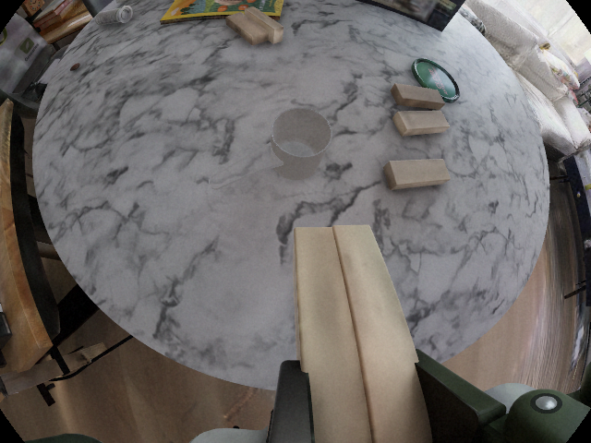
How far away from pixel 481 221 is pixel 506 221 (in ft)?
0.201

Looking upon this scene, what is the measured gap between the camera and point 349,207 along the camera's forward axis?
0.213 metres

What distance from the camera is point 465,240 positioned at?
22.3 centimetres

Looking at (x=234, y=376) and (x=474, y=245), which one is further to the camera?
(x=474, y=245)

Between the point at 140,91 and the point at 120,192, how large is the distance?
5.10 inches

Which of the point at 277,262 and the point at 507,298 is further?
the point at 507,298

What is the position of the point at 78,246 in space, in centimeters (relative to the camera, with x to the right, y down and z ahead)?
(-21.8, 2.5, 17.1)

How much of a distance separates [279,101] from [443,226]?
0.713ft

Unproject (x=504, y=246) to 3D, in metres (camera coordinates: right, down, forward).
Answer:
(0.273, 0.033, 0.230)

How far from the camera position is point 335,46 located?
26.5 centimetres

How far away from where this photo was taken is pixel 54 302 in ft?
0.775

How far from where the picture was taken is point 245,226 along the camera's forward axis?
0.198 metres

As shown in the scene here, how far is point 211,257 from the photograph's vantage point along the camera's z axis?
0.618 feet

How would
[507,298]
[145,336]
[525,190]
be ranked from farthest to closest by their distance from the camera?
[525,190] → [507,298] → [145,336]

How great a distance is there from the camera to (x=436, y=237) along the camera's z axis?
218 millimetres

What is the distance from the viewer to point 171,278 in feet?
0.591

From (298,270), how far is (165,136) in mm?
214
